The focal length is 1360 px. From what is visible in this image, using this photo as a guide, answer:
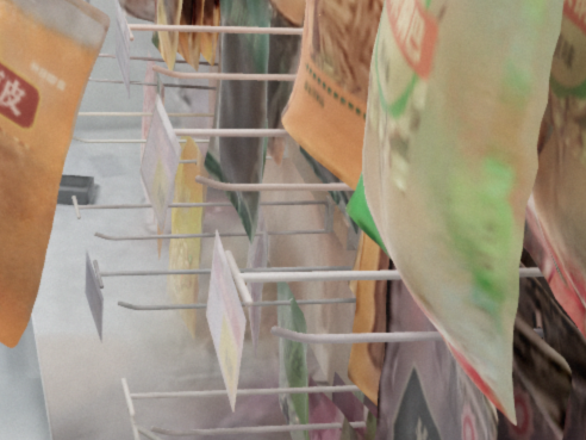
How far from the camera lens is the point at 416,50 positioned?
468mm

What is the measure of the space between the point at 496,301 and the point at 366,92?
0.232 meters

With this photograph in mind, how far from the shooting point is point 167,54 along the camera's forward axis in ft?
5.299

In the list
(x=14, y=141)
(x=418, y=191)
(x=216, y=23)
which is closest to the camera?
(x=418, y=191)

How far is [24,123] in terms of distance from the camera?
2.681ft

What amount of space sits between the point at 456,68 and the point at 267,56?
2.219 feet

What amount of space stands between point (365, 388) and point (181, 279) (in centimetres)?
74.1

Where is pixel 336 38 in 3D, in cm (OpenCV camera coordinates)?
(2.3, -9.4, 70.6)

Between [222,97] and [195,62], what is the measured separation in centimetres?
35.6

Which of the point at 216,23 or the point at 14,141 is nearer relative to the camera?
the point at 14,141

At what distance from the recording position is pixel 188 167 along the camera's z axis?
1659 mm

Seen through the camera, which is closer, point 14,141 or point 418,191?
point 418,191

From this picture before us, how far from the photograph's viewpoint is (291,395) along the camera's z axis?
4.230 feet

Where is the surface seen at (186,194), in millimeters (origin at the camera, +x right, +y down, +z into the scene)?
(-130, -30, 1658)

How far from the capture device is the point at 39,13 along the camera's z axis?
0.801 m

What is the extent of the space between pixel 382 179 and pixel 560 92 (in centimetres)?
7.9

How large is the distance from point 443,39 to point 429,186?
5.3cm

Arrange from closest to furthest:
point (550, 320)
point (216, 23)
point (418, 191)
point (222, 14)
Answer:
point (418, 191) < point (550, 320) < point (222, 14) < point (216, 23)

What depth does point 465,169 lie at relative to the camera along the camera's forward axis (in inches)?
18.05

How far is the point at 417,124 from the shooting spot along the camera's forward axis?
472 millimetres

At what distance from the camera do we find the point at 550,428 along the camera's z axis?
62.9cm

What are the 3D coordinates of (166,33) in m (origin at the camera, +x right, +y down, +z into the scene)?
(-0.150, -0.220, 1.601)
